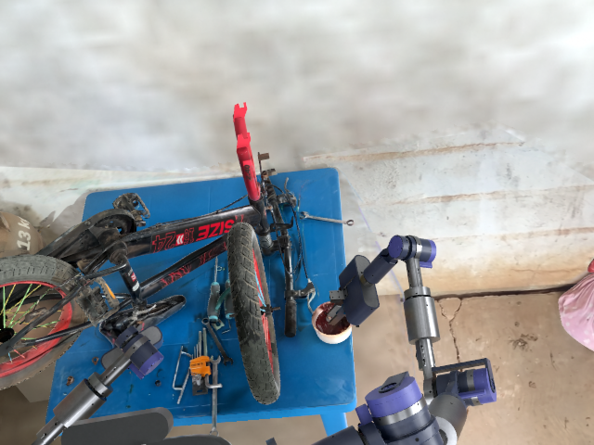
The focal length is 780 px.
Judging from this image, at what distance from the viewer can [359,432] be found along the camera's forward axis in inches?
53.56

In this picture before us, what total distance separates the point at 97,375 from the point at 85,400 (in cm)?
6.3

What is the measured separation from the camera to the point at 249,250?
1736 mm

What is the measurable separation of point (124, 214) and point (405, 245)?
0.668m

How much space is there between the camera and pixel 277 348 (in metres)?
2.041

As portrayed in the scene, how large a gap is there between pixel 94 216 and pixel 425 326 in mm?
808

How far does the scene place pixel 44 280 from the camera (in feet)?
5.861

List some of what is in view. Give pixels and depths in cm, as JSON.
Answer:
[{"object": "bicycle wheel", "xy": [244, 262], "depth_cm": 170.6}]

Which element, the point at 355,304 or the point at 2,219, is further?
the point at 2,219

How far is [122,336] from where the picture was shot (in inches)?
68.97

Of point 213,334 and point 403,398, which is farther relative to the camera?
point 213,334

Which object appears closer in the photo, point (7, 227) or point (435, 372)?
point (435, 372)

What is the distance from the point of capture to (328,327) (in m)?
2.069

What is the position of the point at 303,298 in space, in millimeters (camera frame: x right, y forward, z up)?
(17, 2137, -210)

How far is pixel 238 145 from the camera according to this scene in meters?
1.823

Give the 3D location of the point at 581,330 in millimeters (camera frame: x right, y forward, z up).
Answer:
(995, 2732, -378)

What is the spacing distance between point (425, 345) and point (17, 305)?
98.7 cm

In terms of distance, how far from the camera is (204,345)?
6.833ft
